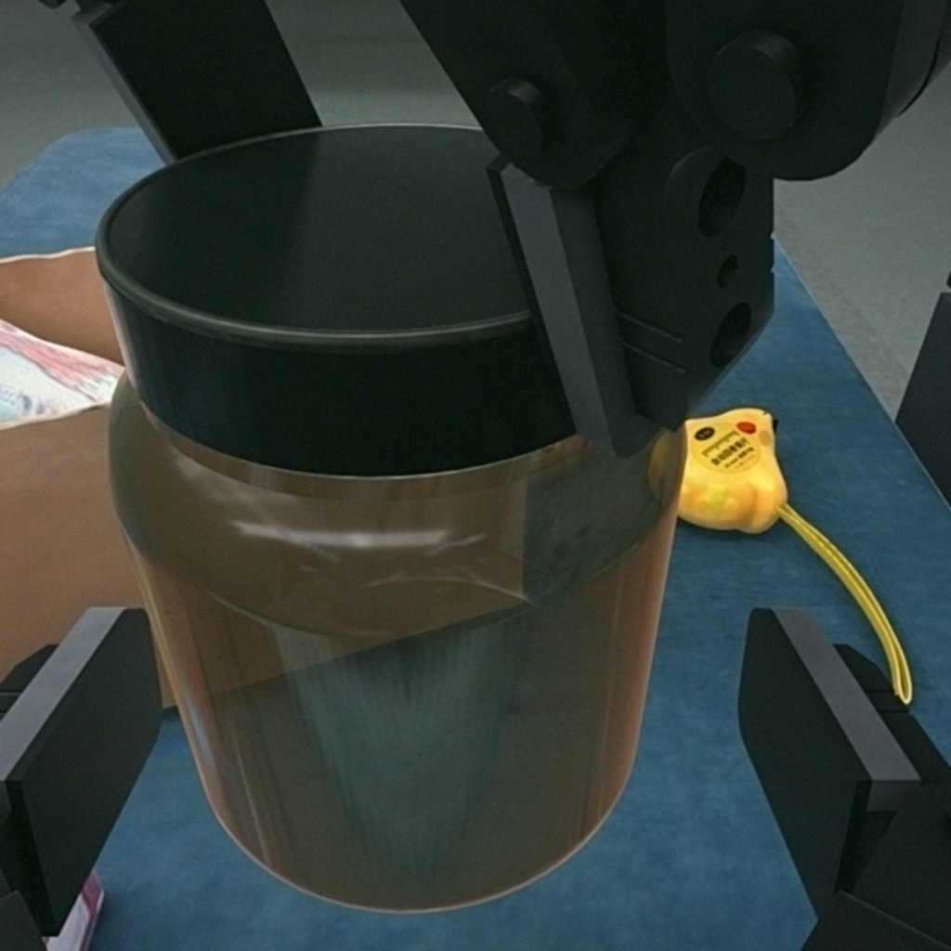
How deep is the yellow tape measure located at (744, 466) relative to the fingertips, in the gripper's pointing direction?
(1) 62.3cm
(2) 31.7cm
2
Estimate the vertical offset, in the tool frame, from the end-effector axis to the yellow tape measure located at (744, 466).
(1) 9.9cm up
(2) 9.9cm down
2
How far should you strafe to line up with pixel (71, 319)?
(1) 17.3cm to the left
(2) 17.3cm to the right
1
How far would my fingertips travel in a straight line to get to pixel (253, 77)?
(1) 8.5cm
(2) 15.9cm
1
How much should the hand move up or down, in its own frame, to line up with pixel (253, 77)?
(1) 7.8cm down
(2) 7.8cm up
2
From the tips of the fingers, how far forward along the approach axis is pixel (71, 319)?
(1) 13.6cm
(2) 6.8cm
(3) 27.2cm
3
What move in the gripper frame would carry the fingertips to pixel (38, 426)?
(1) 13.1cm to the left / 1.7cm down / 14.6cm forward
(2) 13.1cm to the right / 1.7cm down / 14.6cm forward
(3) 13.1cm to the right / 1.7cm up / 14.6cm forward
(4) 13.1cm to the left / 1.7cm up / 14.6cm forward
1
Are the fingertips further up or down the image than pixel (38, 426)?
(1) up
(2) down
2
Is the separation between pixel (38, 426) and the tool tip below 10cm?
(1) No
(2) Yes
1
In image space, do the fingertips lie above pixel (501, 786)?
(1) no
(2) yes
2
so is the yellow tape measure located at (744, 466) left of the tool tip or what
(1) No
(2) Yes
1
